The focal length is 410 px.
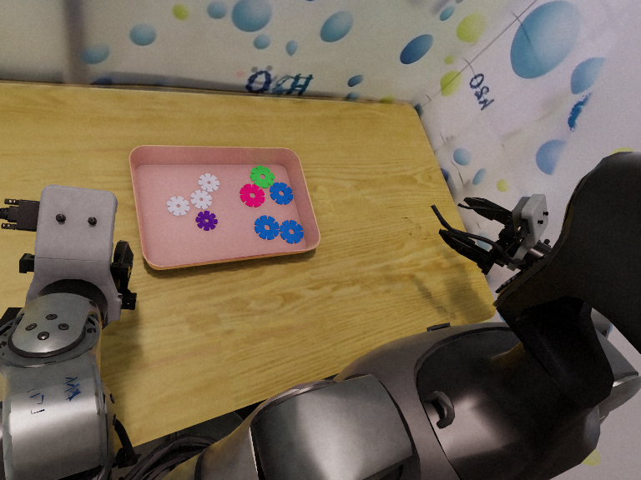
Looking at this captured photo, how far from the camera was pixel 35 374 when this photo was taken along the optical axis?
0.22 metres

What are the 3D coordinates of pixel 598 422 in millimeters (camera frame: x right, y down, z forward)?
(210, 138, 307)

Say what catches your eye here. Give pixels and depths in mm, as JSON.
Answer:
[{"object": "blue snowflake block", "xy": [295, 239], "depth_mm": 659}, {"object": "green snowflake block", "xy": [258, 182], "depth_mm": 668}, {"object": "pink storage tray", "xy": [166, 179], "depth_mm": 602}]

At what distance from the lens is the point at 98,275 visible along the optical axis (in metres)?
0.31

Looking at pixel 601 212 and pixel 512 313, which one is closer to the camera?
pixel 601 212

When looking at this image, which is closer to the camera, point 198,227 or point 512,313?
point 512,313

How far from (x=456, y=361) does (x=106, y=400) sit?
8.95 inches

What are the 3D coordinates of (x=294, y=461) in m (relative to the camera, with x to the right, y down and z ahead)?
(-0.016, 0.132, 0.242)

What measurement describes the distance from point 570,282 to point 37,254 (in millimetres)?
335

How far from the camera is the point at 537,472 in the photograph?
0.26 meters

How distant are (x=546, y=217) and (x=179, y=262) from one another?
50.6cm

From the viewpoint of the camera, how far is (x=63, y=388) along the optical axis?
213 mm

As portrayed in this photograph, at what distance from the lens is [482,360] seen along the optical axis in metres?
0.29

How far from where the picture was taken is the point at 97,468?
0.798 feet

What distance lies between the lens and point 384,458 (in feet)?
0.81

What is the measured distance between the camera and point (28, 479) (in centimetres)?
19.9

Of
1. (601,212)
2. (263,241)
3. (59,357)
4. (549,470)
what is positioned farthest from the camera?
(263,241)

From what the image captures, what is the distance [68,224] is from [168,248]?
0.895 ft
